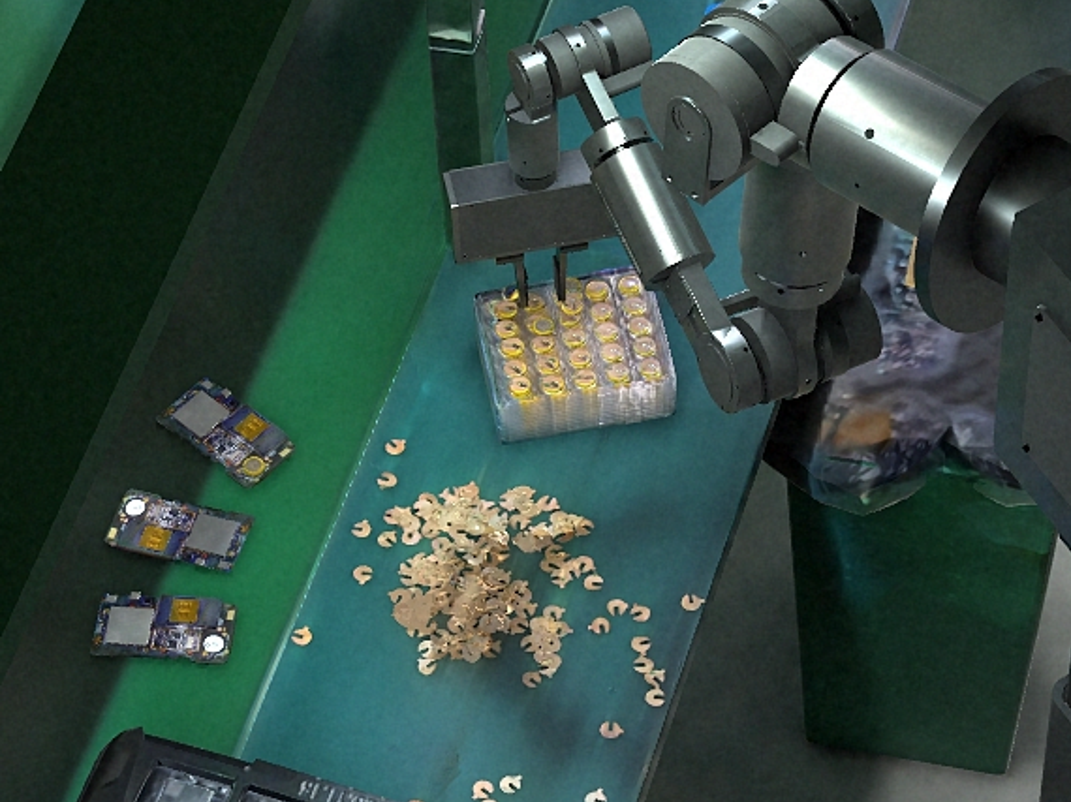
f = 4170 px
<question>What's the end-to-end length of the dark circuit board located at (121, 615), in metres? Format: JSON</question>
<answer>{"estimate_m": 0.13}</answer>
